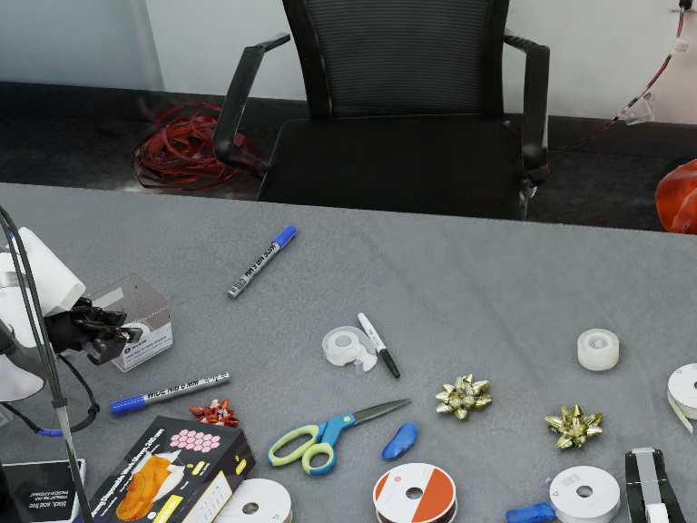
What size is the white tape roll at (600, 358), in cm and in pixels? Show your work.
Actual span ≈ 5.9 cm
Edges: (598, 328), (598, 371)
Apparent span = 371 − 328 = 43 px
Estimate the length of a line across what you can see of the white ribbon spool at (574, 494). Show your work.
Actual span ≈ 8.2 cm
Edges: (549, 494), (619, 494)
Apparent span = 619 − 549 = 70 px
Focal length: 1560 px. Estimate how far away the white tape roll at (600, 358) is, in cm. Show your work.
Depth = focal length × actual span ÷ apparent span = 1560 × 5.9 ÷ 43 = 214.0 cm
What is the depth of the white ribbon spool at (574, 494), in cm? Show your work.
Depth = focal length × actual span ÷ apparent span = 1560 × 8.2 ÷ 70 = 182.7 cm
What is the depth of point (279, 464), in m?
1.95
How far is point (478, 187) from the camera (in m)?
2.80
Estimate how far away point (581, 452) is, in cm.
192.1
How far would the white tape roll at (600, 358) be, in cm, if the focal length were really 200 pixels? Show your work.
Depth = focal length × actual span ÷ apparent span = 200 × 5.9 ÷ 43 = 27.4 cm
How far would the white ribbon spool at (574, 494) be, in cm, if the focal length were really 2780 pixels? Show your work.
Depth = focal length × actual span ÷ apparent span = 2780 × 8.2 ÷ 70 = 325.7 cm
